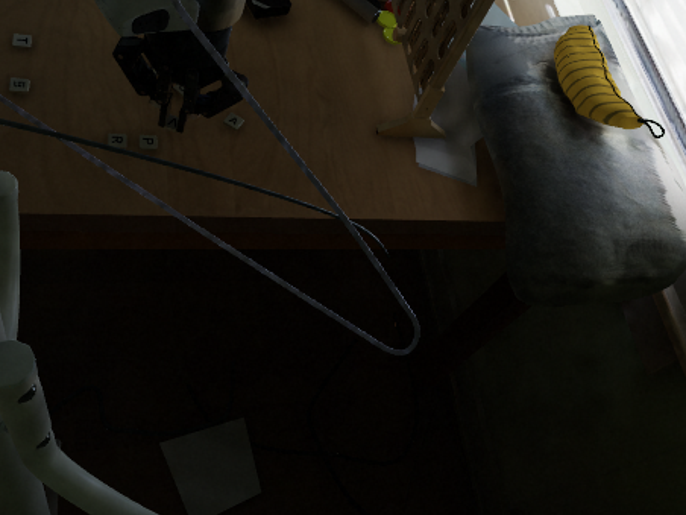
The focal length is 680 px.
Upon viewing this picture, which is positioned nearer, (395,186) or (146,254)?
(395,186)

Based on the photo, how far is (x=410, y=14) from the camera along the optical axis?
2.943 feet

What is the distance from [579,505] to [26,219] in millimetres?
986

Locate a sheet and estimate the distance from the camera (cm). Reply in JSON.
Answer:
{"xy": [196, 458], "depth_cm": 133.9}

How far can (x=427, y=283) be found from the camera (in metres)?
1.677

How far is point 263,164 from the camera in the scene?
79.9cm

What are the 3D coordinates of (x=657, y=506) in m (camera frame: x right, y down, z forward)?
(0.465, 0.367, 1.010)

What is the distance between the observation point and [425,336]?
1622 millimetres

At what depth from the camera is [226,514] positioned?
131.5cm

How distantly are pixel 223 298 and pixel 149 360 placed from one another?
0.678 ft

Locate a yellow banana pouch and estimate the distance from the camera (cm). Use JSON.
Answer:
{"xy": [595, 76], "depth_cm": 83.5}

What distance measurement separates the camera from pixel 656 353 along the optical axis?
0.983 m

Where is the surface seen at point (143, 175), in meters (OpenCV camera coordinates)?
(-0.216, -0.089, 0.746)

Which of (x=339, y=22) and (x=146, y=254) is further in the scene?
(x=146, y=254)

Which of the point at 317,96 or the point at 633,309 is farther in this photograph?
the point at 633,309

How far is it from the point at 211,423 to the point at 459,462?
1.762ft

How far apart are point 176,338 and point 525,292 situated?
863 mm

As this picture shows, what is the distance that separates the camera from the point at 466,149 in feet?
2.973

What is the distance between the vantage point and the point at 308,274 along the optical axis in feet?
5.283
